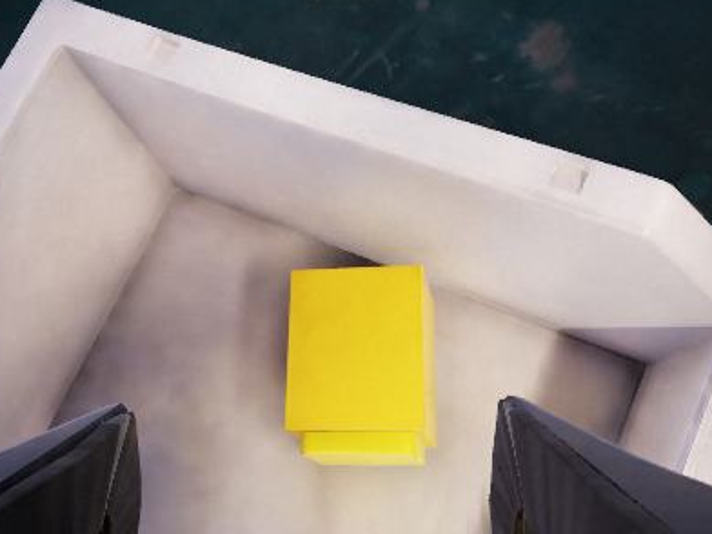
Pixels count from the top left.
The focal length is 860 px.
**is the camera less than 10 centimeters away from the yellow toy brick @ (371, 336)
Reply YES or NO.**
NO.

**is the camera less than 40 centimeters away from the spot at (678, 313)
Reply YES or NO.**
YES.

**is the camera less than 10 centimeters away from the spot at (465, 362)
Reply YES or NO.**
NO.

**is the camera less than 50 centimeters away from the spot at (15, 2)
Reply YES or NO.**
YES.

